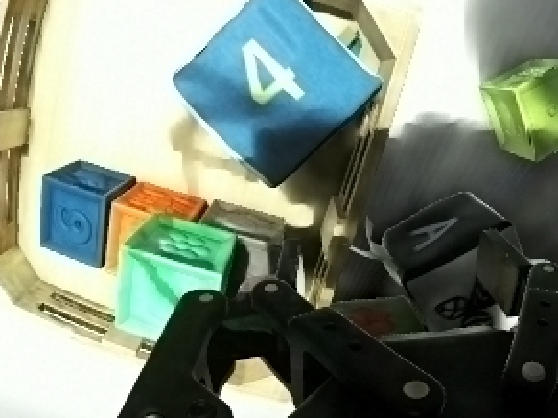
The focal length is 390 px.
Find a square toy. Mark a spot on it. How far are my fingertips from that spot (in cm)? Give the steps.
Where the fingertips would meet: at (388, 245), depth ≈ 16.5 cm
Square toy: at (282, 62), depth ≈ 18.4 cm
Ahead = object depth - fingertip depth = 18.4 - 16.5 = 1.9 cm
Right of the fingertips ≈ -4.7 cm
Down from the fingertips ≈ -8.4 cm
Straight-line distance = √(ahead² + right² + down²) = √(1.9² + (-4.7)² + (-8.4)²) = 9.8 cm
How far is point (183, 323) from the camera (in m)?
0.092
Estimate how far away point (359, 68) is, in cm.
19.0
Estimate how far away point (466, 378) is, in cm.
7.1
